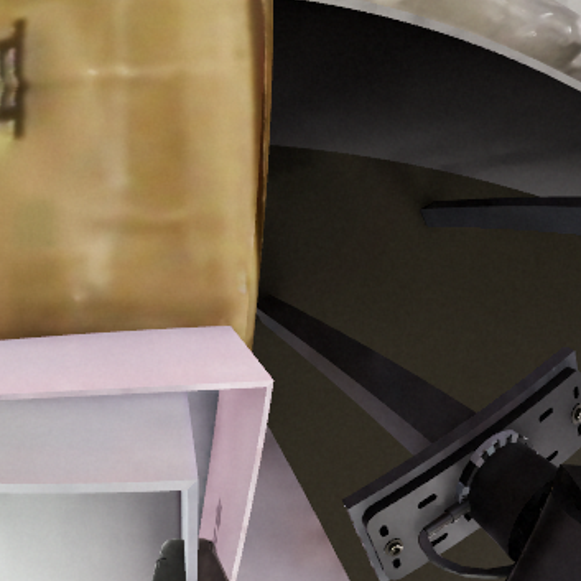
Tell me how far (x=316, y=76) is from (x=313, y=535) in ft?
1.70

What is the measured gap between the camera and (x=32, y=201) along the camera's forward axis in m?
0.15

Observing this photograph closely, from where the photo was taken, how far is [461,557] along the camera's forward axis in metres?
1.30

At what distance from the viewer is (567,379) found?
303 millimetres

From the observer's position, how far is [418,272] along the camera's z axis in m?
1.11

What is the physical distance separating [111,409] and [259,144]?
11.9 centimetres

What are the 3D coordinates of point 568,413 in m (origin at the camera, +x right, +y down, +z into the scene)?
(0.217, 0.077, 0.309)

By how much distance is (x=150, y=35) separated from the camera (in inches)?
6.25

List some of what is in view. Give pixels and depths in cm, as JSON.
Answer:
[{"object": "pink box", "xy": [224, 428], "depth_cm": 15.8}, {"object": "brown cardboard box", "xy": [97, 175], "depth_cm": 15.9}]

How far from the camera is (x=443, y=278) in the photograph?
1132mm

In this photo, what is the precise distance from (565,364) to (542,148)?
1.841 ft

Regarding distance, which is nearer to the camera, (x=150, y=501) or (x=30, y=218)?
(x=150, y=501)

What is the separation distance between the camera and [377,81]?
1.807 feet

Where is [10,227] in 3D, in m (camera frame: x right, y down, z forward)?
(-0.101, -0.028, 0.152)

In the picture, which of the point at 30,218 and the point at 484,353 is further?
the point at 484,353

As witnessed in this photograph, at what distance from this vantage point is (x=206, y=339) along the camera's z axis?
153 millimetres

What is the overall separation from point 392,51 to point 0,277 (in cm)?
44.9

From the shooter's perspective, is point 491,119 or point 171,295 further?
point 491,119
